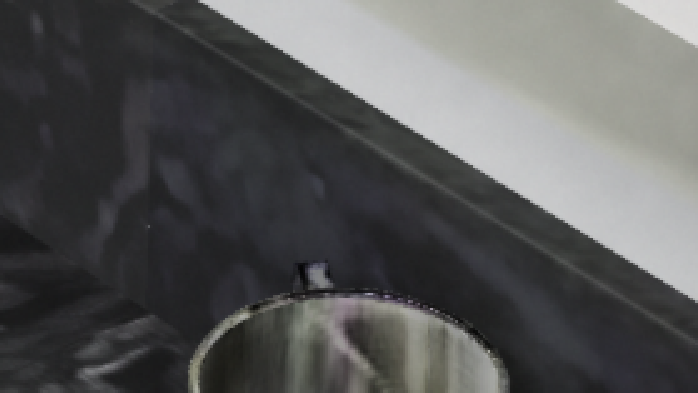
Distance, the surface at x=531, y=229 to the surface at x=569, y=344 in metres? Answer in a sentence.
The vector from the surface at x=531, y=229 to the surface at x=569, y=344 has a length of 0.03 m.
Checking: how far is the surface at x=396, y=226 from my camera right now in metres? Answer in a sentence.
The camera's distance to the surface at x=396, y=226 comes out to 1.77 m.
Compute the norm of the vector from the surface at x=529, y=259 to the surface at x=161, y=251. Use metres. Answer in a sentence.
The surface at x=161, y=251 lies at a distance from the surface at x=529, y=259 of about 0.16 m.
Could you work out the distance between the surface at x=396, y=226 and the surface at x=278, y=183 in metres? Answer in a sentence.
Between the surface at x=396, y=226 and the surface at x=278, y=183, the distance is 0.05 m.
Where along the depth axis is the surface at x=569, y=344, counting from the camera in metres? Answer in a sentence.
The distance from the camera to the surface at x=569, y=344 is 1.73 m.
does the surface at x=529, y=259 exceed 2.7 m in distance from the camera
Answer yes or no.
no
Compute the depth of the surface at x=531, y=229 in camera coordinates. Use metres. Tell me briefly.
The surface at x=531, y=229 sits 1.73 m from the camera.
